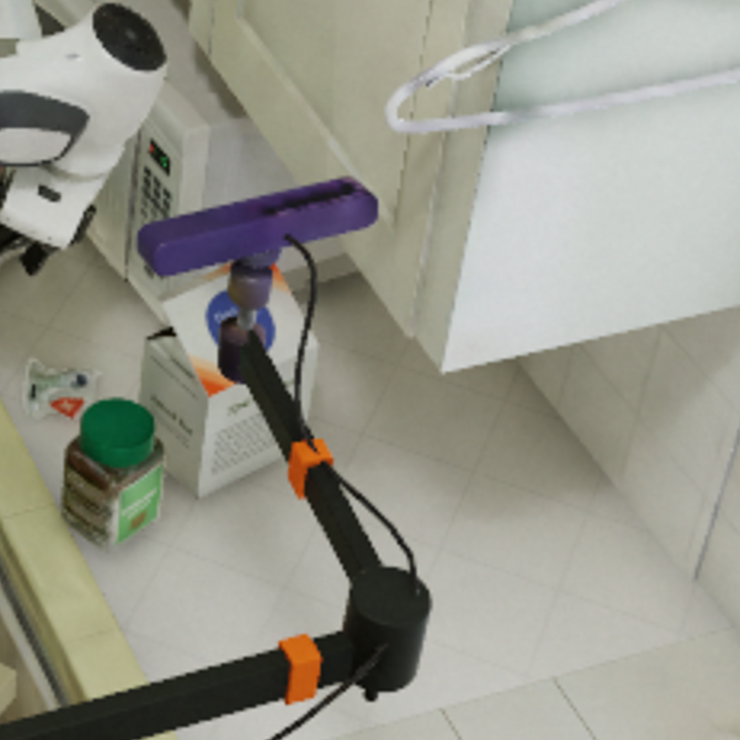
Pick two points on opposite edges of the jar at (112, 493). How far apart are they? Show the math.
Physical size: about 9.0 cm
Edges: (61, 493), (163, 493)
Size in pixels = 163 - 61 = 102 px
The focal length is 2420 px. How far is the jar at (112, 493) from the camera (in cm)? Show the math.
Depth = focal length * physical size / size in pixels = 2420 * 9.0 / 102 = 213.5 cm
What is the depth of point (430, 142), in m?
1.80
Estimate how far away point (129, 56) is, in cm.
188.9
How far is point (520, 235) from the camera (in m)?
1.80
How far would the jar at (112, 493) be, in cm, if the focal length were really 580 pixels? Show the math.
Depth = focal length * physical size / size in pixels = 580 * 9.0 / 102 = 51.2 cm
